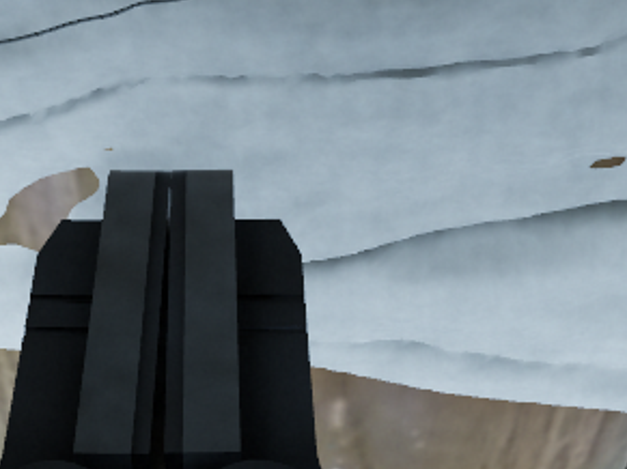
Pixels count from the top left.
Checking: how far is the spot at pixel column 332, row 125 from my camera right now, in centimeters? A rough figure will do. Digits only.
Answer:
17
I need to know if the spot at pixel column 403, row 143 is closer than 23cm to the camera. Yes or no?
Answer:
Yes.
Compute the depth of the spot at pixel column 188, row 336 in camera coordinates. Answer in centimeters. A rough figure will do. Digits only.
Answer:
11
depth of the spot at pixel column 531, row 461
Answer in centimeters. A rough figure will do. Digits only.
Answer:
26
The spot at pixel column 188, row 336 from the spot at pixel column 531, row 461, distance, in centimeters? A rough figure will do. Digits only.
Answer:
16
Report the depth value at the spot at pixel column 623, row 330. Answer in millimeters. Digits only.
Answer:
213
